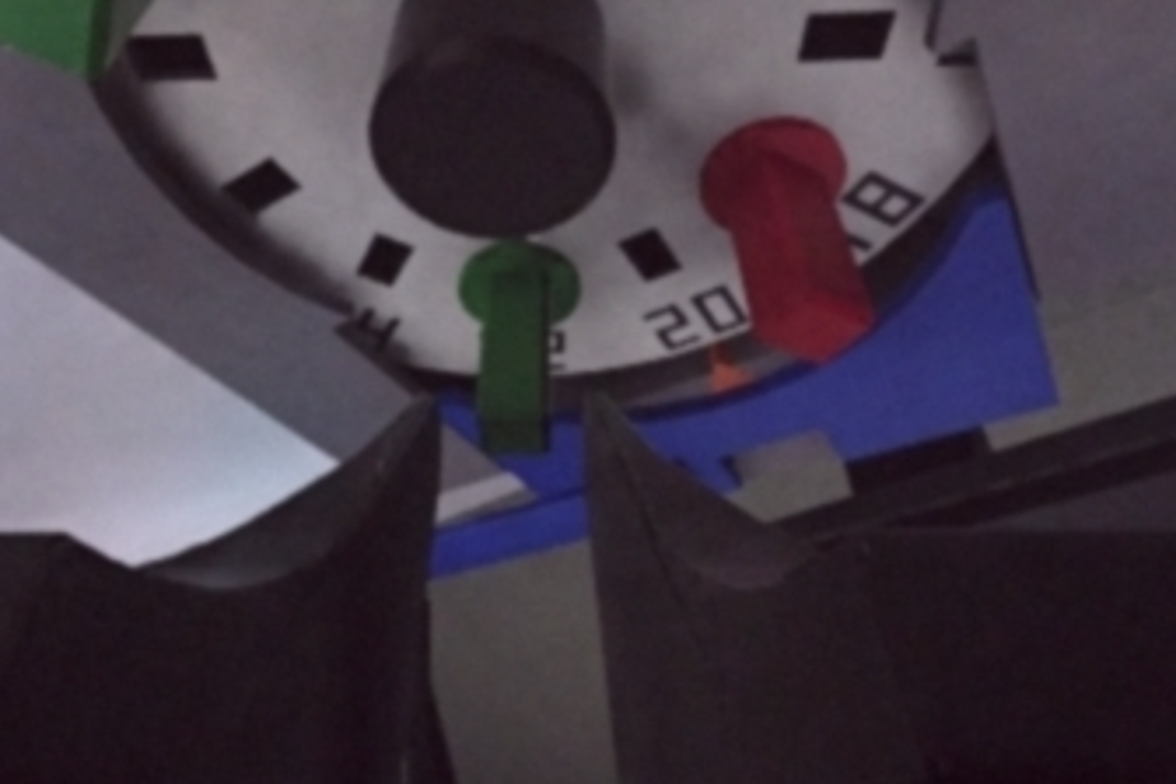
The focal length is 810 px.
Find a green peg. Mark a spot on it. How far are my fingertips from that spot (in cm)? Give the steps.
Where the fingertips would meet: pixel (508, 386), depth: about 14.5 cm
Green peg: pixel (530, 274), depth: about 16.0 cm
Forward = object depth - fingertip depth = 16.0 - 14.5 = 1.5 cm
Right of the fingertips: about 0.4 cm
Down from the fingertips: about -2.1 cm
Total distance = sqrt(forward^2 + right^2 + down^2) = sqrt(1.5^2 + 0.4^2 + (-2.1)^2) = 2.6 cm
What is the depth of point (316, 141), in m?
0.143
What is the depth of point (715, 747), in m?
0.059
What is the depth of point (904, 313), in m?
0.158
